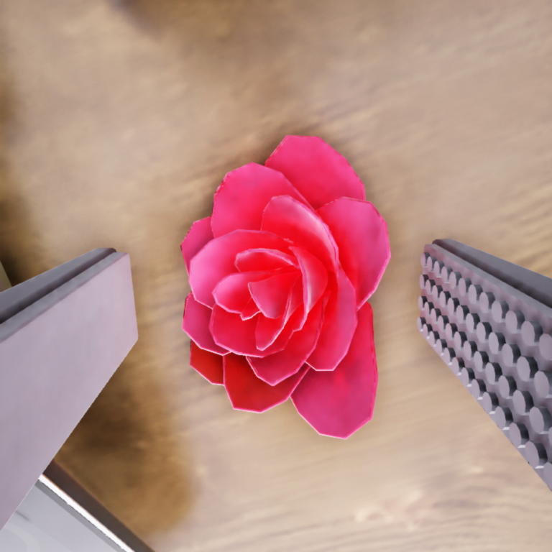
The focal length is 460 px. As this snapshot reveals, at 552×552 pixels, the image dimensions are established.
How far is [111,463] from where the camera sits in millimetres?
133

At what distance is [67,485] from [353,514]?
0.284 feet

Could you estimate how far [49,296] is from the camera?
0.221ft

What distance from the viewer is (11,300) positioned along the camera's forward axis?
0.06 meters

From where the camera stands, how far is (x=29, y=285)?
7.0 cm

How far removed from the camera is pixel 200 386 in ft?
0.42

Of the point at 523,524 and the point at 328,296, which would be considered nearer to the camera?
the point at 328,296

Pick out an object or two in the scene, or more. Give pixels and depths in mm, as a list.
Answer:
- red artificial rose (286, 290): 93 mm

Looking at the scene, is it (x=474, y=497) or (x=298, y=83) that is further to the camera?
(x=474, y=497)

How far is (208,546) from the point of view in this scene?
14.1 centimetres

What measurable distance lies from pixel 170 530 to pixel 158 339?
0.06 metres

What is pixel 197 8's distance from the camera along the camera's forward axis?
0.10m

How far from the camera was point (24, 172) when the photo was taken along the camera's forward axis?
0.367 feet

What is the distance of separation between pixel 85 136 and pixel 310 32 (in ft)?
0.19

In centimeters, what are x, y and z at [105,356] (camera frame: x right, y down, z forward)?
(-3.1, 1.4, 8.3)

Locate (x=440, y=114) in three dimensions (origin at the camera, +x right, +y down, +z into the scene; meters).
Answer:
(0.039, -0.038, 0.109)

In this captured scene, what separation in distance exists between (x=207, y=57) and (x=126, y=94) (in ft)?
0.07
